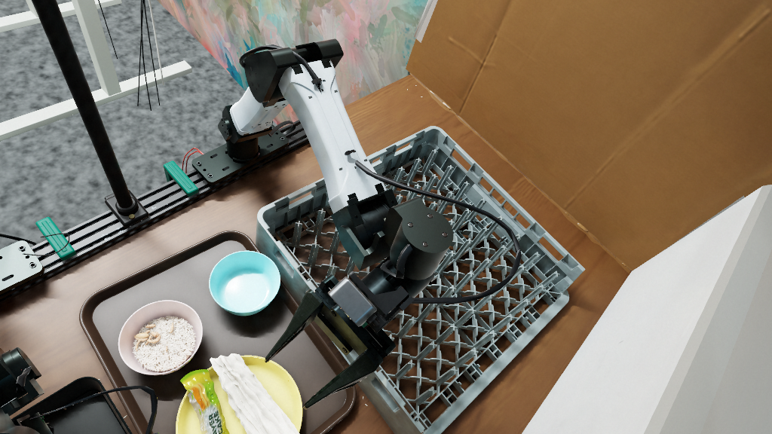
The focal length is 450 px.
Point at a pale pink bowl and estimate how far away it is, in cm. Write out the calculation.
Location: (158, 307)
Edge pixels: (160, 300), (160, 375)
Size in pixels = 375 - 300 = 75 px
Actual size: about 11.6 cm
Depth = focal length * actual size / size in pixels = 450 * 11.6 / 75 = 69.6 cm
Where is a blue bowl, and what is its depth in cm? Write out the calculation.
Location: (238, 273)
Edge pixels: (220, 306), (269, 257)
Size in pixels = sqrt((269 - 220)^2 + (306 - 257)^2) = 69 px
Actual size: about 11.7 cm
Depth = focal length * actual size / size in pixels = 450 * 11.7 / 69 = 76.3 cm
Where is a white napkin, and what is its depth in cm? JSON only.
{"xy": [267, 417], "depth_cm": 68.8}
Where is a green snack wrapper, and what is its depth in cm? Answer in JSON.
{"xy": [208, 411], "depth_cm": 67.7}
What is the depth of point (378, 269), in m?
0.507
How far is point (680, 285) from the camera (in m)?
0.748
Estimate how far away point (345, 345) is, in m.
0.485
